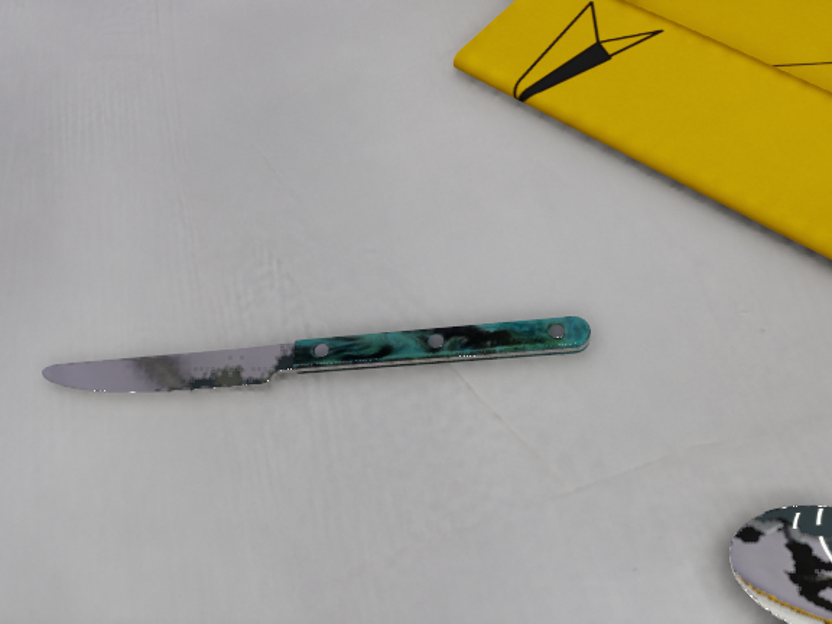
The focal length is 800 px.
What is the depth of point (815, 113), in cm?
33.0
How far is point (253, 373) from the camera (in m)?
0.328
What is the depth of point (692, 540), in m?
0.266
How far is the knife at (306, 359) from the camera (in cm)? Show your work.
Physical span ≈ 22.3 cm
Opposite edges: (57, 385), (590, 331)
Span in pixels = √((590 - 57)² + (385 - 331)²) = 536 px
Depth = focal length × physical span / span in pixels = 800 × 22.3 / 536 = 33.3 cm
